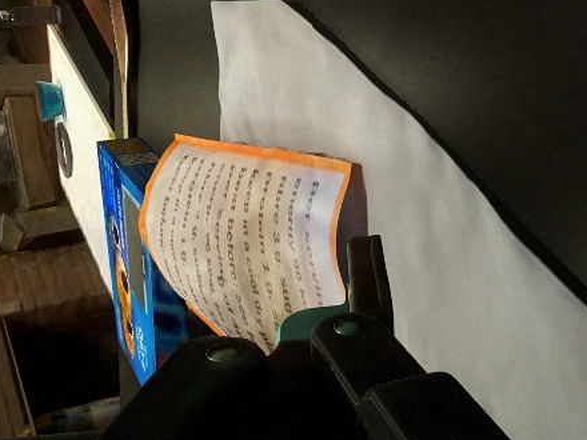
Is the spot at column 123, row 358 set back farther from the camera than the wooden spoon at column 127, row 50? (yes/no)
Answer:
yes
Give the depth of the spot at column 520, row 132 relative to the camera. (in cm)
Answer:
around 27.7 cm
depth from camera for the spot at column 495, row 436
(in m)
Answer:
around 0.090 m
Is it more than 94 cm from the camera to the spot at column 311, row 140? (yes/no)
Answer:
no
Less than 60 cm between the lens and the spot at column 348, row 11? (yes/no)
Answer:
yes
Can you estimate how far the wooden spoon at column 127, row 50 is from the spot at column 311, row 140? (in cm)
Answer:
around 33.6 cm
